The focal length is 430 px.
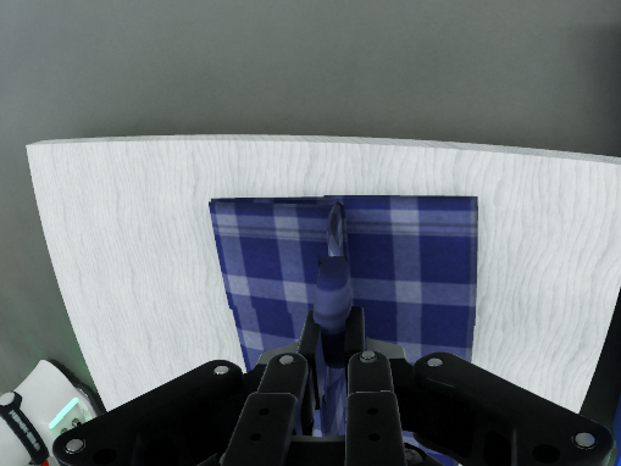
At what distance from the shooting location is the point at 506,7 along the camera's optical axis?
235 millimetres

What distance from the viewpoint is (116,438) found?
0.087 metres

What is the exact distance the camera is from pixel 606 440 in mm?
67

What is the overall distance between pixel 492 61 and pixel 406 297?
165 millimetres

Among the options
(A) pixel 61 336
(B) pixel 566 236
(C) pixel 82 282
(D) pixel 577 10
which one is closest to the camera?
(B) pixel 566 236

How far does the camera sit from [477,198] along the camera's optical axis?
0.645ft

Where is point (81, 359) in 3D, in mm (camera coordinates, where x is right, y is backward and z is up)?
(-381, -626, -207)

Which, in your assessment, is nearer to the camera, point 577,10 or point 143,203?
point 577,10

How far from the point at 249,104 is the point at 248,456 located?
0.987 feet

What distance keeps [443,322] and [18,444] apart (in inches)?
27.42

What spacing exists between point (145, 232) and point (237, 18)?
18.0cm

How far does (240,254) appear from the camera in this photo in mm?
259

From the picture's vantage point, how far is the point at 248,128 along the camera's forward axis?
0.345 meters

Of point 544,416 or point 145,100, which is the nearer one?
point 544,416

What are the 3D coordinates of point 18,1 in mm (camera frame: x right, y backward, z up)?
(-385, -414, 289)

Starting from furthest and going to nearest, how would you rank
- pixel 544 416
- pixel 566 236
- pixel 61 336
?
1. pixel 61 336
2. pixel 566 236
3. pixel 544 416

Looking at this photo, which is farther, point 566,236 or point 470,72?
point 470,72

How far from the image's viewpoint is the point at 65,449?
0.269 feet

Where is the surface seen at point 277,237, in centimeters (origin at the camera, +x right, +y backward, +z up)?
(-1.9, -24.4, -0.2)

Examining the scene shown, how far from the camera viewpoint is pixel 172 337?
335 millimetres

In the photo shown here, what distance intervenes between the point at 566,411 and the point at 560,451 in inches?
0.57

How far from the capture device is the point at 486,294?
216 mm

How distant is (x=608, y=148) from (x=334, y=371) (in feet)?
0.758
